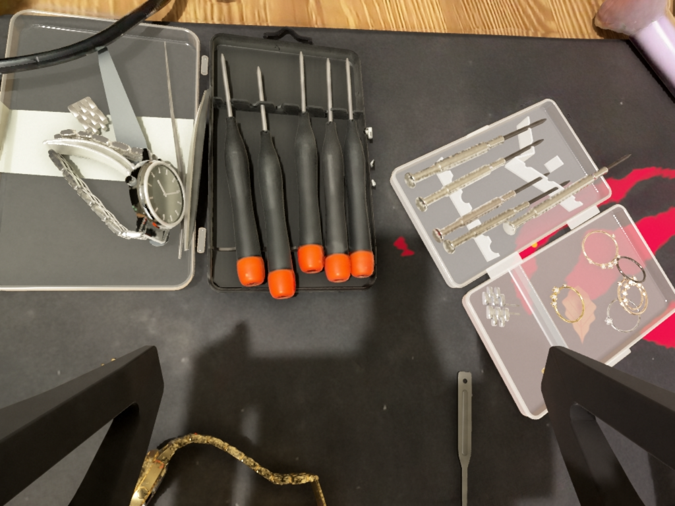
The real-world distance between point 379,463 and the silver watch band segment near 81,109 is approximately 197mm.
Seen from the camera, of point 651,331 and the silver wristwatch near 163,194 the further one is point 651,331.
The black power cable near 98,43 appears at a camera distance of 197mm.
